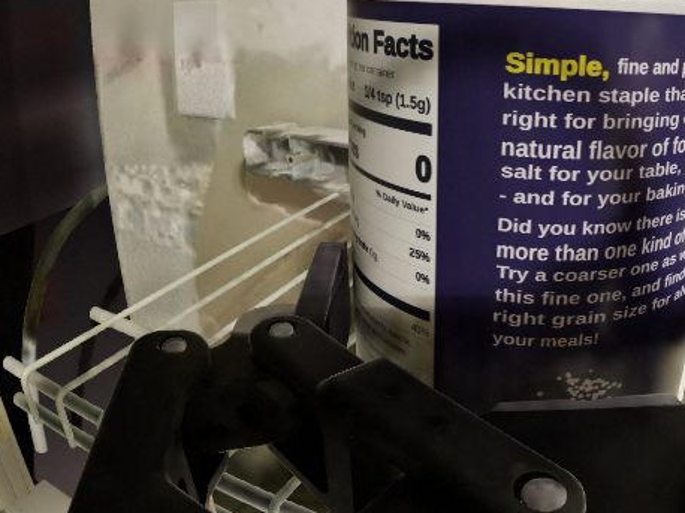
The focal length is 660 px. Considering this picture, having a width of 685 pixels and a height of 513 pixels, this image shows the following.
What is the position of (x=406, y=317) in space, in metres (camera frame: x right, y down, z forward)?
(0.012, 0.012, 0.131)

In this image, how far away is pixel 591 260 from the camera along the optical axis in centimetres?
11.0

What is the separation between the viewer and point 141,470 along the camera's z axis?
8.4cm

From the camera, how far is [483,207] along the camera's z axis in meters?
0.111

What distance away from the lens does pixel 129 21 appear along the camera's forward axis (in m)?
0.588

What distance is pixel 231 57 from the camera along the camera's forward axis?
537mm

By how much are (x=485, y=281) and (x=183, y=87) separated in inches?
20.24

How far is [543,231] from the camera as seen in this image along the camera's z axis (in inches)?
4.27

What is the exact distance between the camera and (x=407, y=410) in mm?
87

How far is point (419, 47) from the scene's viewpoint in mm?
107

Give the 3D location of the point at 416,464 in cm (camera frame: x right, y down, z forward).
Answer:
(0.9, 2.6, 8.0)

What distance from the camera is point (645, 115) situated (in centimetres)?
10.0

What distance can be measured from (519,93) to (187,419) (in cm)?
7.8

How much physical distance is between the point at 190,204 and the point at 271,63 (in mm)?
176

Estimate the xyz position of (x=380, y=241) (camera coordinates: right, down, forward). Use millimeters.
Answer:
(8, -3, 131)
